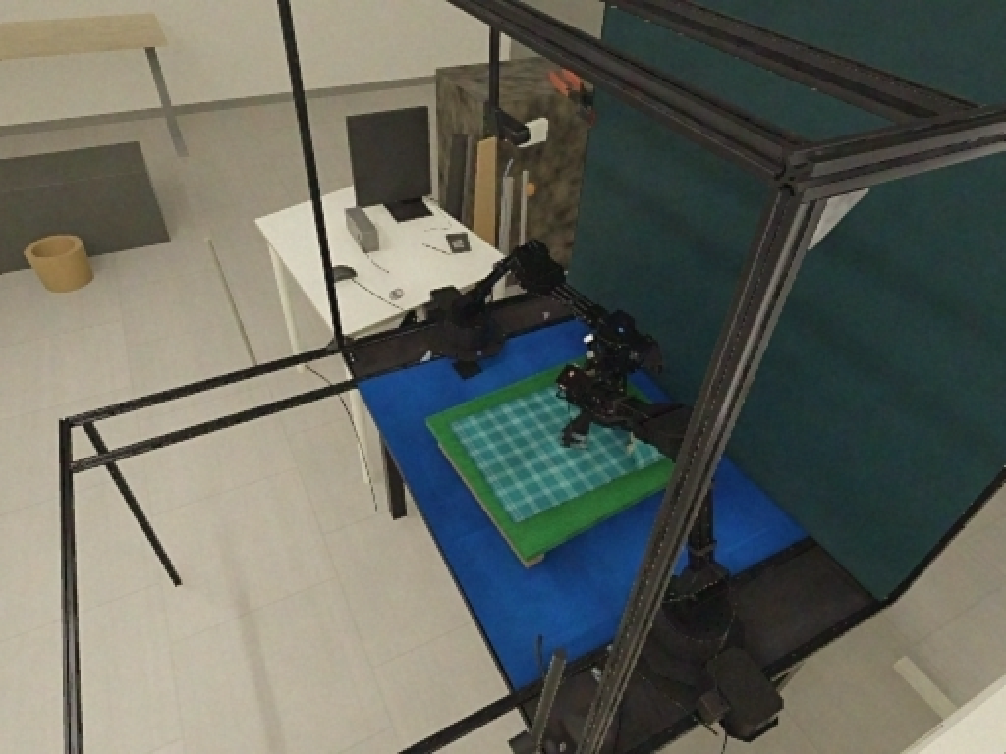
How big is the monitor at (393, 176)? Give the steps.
Real size: about 38.1 cm
Edge pixels: (386, 110), (399, 221)
Apparent size = sqrt((399 - 386)^2 + (221 - 110)^2) = 112 px
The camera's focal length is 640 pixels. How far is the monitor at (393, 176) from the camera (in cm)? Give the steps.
Depth = focal length * real size / apparent size = 640 * 38.1 / 112 = 217.7 cm
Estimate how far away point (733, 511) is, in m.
1.40
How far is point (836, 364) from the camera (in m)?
1.20
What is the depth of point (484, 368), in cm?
171.6
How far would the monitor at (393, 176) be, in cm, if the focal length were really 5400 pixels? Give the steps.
Depth = focal length * real size / apparent size = 5400 * 38.1 / 112 = 1837.0 cm
